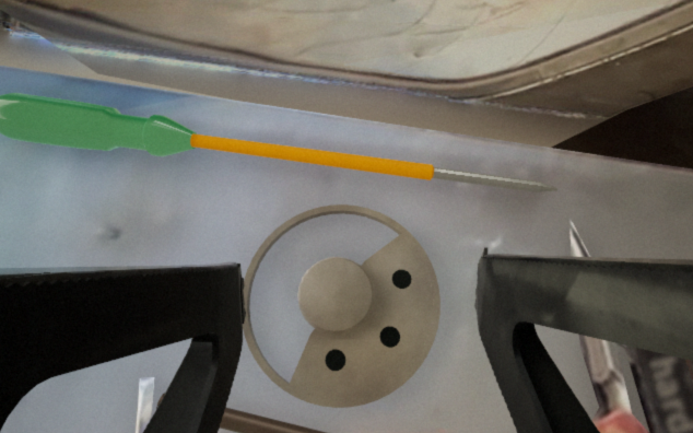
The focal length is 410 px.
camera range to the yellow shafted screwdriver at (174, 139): 7.6 inches
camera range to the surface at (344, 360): 6.7 inches
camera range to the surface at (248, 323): 6.9 inches
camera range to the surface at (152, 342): 1.8 inches
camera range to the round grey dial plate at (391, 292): 7.1 inches
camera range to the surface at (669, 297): 1.4 inches
